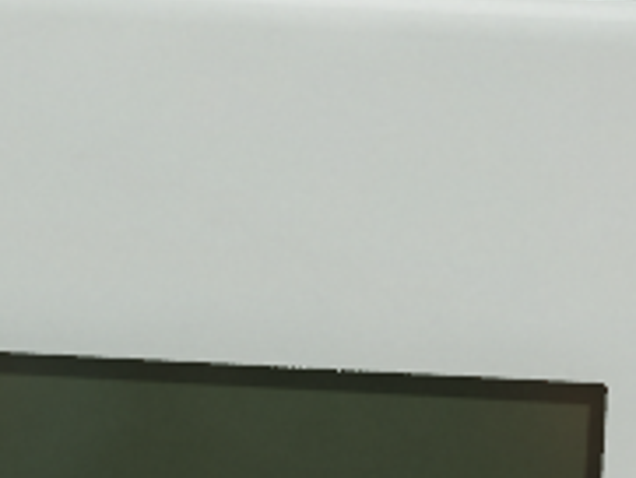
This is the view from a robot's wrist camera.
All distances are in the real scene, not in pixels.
(1) how far is it the point at (455, 261) to the point at (26, 465)
Roughly is fine.
Solution: 2 cm.
(2) Distance of the point at (455, 261) from the lens?
Options: 15 cm | 8 cm | 4 cm
Solution: 8 cm
(3) how far away is the point at (328, 82) from the point at (560, 216)
Roughly is fine.
Solution: 1 cm.
